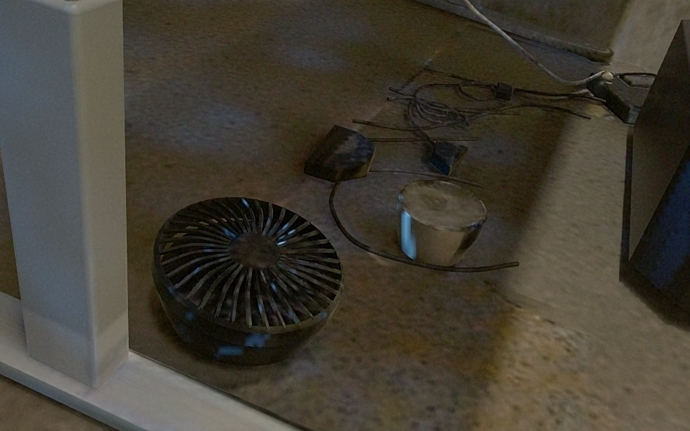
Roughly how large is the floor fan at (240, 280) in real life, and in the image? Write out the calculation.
True size ≈ 19.6 cm
Endpoints: (152, 250), (333, 313)
Apparent size = sqrt((333 - 152)^2 + (313 - 250)^2) = 192 px
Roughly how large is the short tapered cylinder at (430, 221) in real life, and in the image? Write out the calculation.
True size ≈ 11.2 cm
Endpoints: (396, 215), (482, 230)
Apparent size = sqrt((482 - 396)^2 + (230 - 215)^2) = 87 px
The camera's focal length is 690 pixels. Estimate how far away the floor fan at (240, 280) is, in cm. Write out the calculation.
Depth = focal length * true size / apparent size = 690 * 19.6 / 192 = 70.4 cm
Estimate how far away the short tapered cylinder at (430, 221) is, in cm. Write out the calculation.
Depth = focal length * true size / apparent size = 690 * 11.2 / 87 = 88.8 cm
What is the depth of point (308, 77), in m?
1.34
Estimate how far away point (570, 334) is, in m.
0.85
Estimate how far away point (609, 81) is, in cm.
147.9
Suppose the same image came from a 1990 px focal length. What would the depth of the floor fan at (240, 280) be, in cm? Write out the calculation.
Depth = focal length * true size / apparent size = 1990 * 19.6 / 192 = 203.1 cm
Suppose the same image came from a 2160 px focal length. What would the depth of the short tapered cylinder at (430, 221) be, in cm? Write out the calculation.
Depth = focal length * true size / apparent size = 2160 * 11.2 / 87 = 278.1 cm
